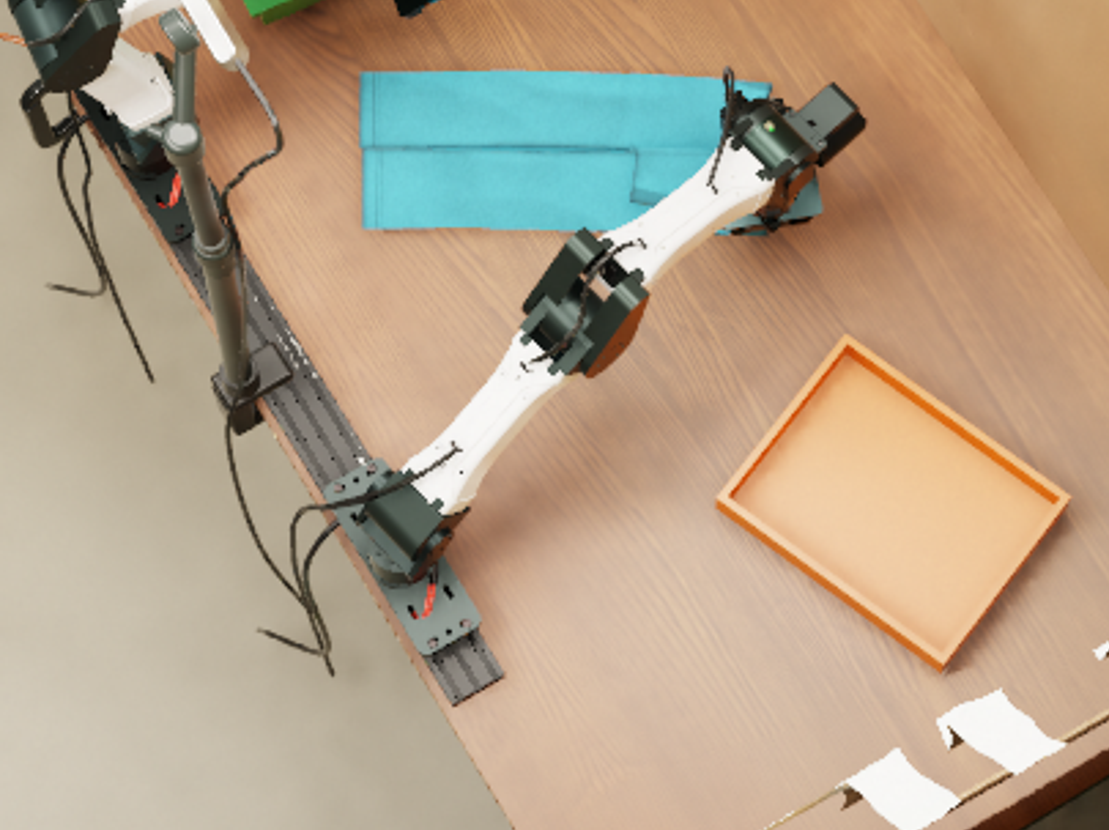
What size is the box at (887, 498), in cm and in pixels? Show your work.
Physical span ≈ 28.4 cm
Edges: (780, 419), (1007, 586)
Apparent span = √((1007 − 780)² + (586 − 419)²) = 282 px
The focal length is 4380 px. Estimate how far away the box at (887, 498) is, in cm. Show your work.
Distance = focal length × physical span ÷ apparent span = 4380 × 28.4 ÷ 282 = 441.1 cm
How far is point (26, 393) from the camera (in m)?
5.152
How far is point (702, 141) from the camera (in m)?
4.487
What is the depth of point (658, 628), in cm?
435.3
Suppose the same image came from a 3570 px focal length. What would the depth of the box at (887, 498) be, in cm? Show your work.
Distance = focal length × physical span ÷ apparent span = 3570 × 28.4 ÷ 282 = 359.5 cm
